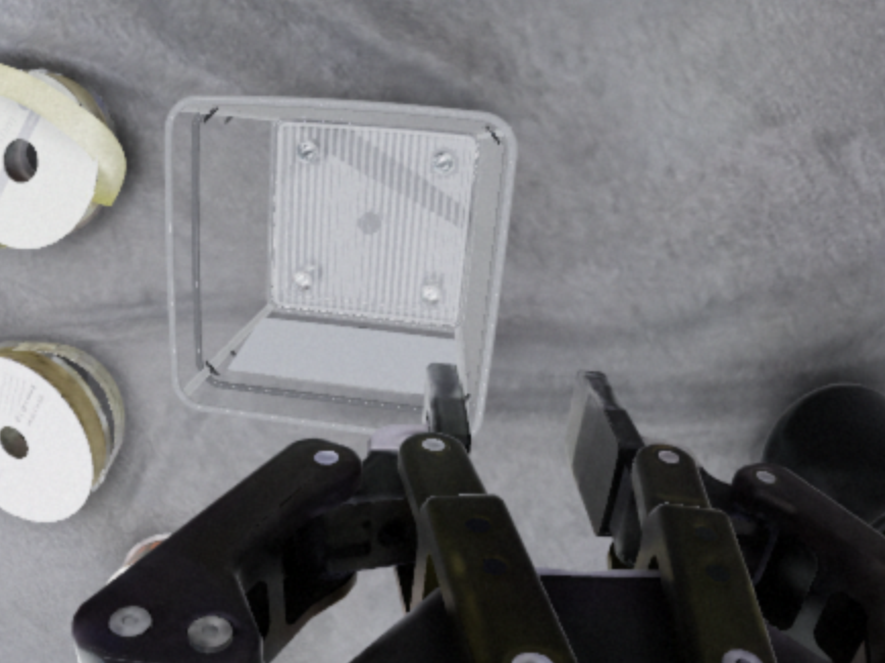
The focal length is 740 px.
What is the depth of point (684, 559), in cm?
9.4
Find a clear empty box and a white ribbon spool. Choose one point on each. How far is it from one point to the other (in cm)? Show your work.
Clear empty box: pixel (308, 272), depth ~ 28.5 cm
White ribbon spool: pixel (27, 209), depth ~ 29.4 cm
Offset across the image ~ 13.7 cm
Depth offset = 29.4 - 28.5 = 0.9 cm
Distance = sqrt(offset across the image**2 + depth offset**2) = sqrt(13.7**2 + 0.9**2) = 13.7 cm
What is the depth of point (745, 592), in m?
0.088
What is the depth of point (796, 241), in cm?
27.5
